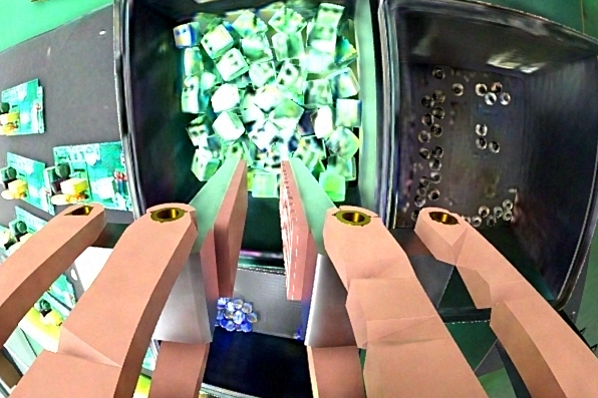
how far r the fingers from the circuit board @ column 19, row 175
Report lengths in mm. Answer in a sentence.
The separation between the fingertips and the circuit board @ column 19, row 175 measures 259 millimetres.
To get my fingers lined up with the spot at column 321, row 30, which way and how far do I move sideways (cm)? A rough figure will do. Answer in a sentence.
To line the gripper up with the spot at column 321, row 30, it needs to move 2 centimetres right.
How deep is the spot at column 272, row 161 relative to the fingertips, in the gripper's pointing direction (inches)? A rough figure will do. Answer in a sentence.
Depth-wise, along the approach, the spot at column 272, row 161 lies in front of the fingers by 1 inch.
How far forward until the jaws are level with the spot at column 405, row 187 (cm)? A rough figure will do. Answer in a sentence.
The gripper's remaining advance to be level with the spot at column 405, row 187 is 2 centimetres.
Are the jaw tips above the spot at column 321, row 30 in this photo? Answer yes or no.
No.
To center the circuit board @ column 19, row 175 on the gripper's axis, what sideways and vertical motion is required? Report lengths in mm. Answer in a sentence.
The alignment correction needed for the circuit board @ column 19, row 175 in the end effector's frame is 240 millimetres left and 20 millimetres down.
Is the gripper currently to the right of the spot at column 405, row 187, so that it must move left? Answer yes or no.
No
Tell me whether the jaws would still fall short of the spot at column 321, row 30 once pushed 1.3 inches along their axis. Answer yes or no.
No
